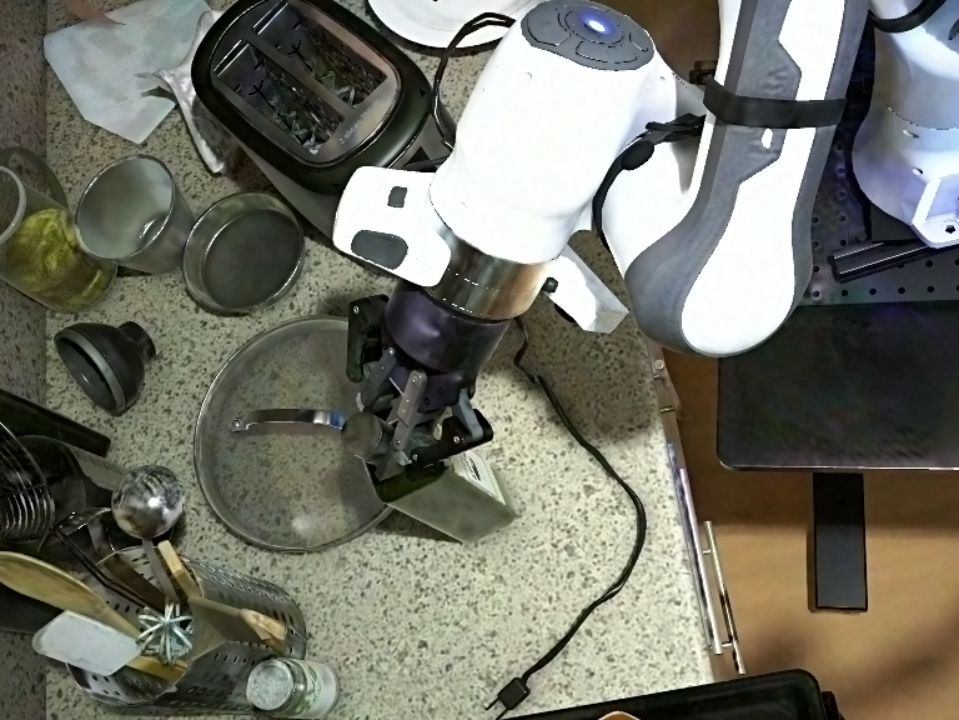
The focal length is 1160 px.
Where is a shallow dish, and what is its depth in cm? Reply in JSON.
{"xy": [246, 264], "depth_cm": 117.4}
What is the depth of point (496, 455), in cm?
105.0
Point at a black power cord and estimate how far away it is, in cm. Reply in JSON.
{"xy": [518, 688], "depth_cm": 96.5}
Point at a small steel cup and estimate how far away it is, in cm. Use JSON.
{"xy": [147, 220], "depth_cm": 121.3}
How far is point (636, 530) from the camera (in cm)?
100.0
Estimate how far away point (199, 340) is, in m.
1.16
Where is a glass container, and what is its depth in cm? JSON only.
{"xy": [25, 229], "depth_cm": 107.4}
